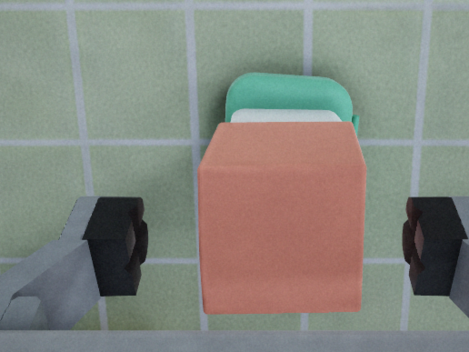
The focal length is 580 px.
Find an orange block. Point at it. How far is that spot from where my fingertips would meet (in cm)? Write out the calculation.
Where the fingertips would meet: pixel (275, 213), depth ≈ 14.7 cm
Orange block: pixel (294, 194), depth ≈ 11.9 cm
Ahead = object depth - fingertip depth = 11.9 - 14.7 = -2.8 cm
Right of the fingertips ≈ 0.4 cm
Down from the fingertips ≈ -0.8 cm
Straight-line distance = √(ahead² + right² + down²) = √((-2.8)² + 0.4² + (-0.8)²) = 2.9 cm
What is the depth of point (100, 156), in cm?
20.7
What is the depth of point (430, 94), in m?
0.200
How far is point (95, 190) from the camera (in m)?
0.211
